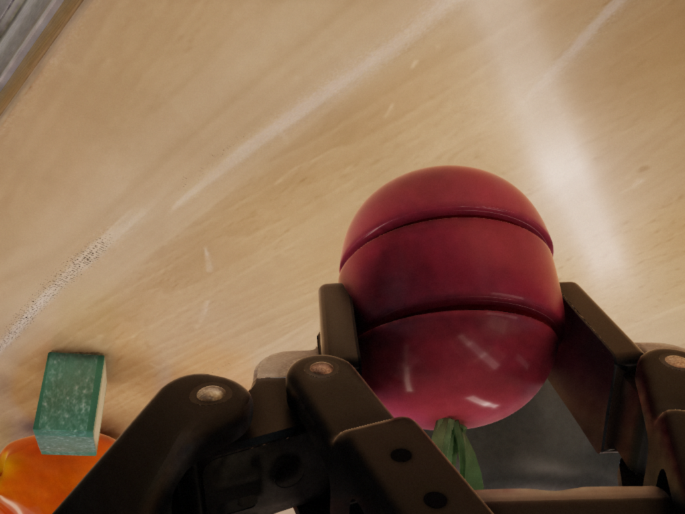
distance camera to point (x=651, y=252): 29 centimetres
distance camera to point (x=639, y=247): 29 centimetres
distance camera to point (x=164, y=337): 33 centimetres
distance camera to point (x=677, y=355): 12 centimetres
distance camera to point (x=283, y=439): 11 centimetres
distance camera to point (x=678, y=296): 32 centimetres
